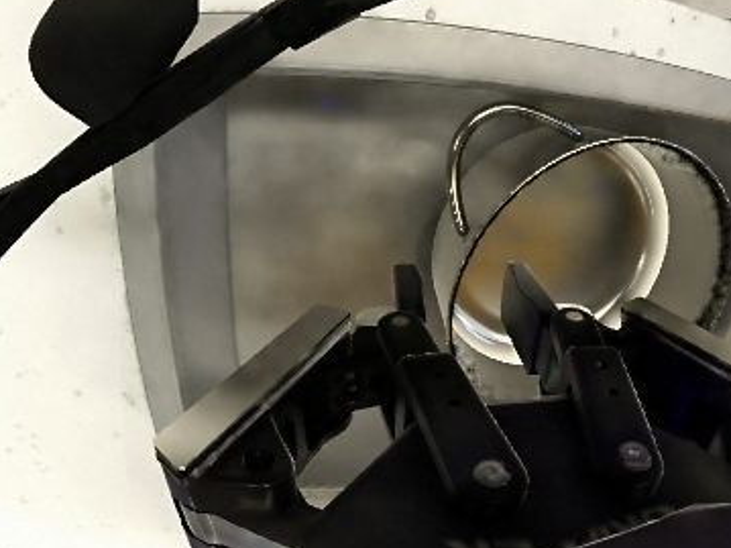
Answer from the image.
With the gripper as reference, the spot at (499,135) sits to the right.
The approach depth from the fingertips to the spot at (499,135) is about 58 mm.
For the fingers to line up with the spot at (396,245), the hand should shift 19 mm left.
